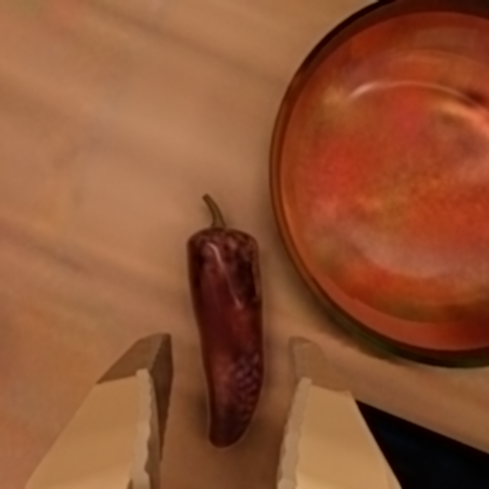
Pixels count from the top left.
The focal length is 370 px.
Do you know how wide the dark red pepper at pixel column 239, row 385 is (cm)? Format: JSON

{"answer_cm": 3.9}

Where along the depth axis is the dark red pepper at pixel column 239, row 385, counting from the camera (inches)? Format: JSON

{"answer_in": 8.0}

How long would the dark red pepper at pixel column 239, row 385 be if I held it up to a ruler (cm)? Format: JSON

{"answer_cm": 13.5}

